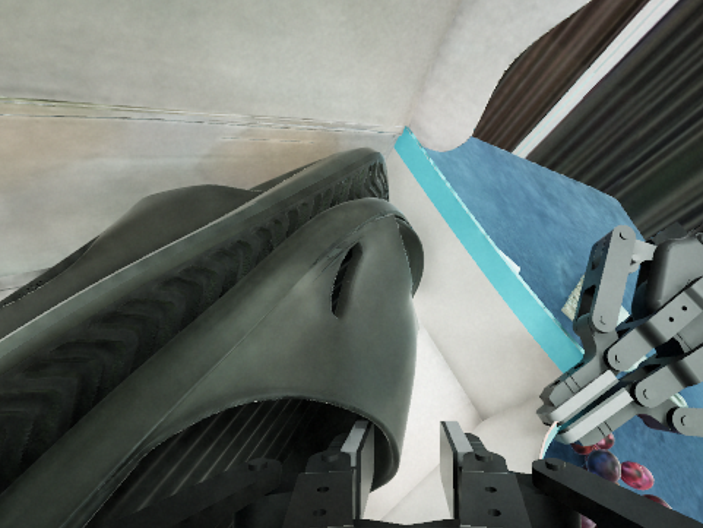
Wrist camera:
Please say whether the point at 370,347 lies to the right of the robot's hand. No.
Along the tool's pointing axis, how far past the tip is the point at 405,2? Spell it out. Two centimetres.
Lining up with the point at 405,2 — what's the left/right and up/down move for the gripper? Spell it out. Left zero centimetres, up twenty-one centimetres.
